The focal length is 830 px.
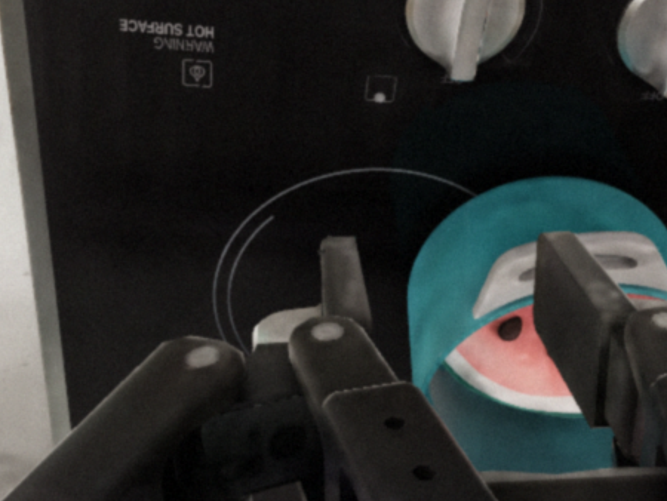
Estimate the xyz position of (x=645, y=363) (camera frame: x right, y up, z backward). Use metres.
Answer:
(0.042, -0.015, -0.115)

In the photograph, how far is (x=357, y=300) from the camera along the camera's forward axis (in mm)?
139

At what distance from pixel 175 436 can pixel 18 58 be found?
0.777ft

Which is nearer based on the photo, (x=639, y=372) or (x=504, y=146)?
(x=639, y=372)

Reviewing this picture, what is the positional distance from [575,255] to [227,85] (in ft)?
0.606

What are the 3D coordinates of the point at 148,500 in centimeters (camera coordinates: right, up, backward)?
(-2.2, -3.0, -10.0)

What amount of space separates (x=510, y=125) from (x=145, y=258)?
161 mm

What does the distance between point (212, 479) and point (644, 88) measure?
0.248 m

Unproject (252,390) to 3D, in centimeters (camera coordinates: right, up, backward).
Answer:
(-1.2, -2.0, -12.0)

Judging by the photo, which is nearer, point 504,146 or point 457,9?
point 457,9

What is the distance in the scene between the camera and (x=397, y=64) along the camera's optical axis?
0.301 meters

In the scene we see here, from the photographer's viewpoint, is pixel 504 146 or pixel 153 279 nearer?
pixel 504 146

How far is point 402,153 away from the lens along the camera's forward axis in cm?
32.3

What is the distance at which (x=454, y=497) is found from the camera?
84mm

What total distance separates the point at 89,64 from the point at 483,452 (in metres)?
0.216

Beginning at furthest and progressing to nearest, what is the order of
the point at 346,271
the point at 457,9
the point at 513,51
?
the point at 513,51 > the point at 457,9 > the point at 346,271

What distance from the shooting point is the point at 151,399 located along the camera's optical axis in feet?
0.355

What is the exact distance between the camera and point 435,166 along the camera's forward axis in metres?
0.327

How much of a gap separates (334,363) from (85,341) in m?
0.292

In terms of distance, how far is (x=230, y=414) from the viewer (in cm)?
11.6

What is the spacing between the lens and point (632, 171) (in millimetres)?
328

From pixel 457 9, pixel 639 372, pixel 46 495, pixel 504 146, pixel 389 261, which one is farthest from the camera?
pixel 389 261

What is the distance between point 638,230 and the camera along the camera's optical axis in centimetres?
29.3
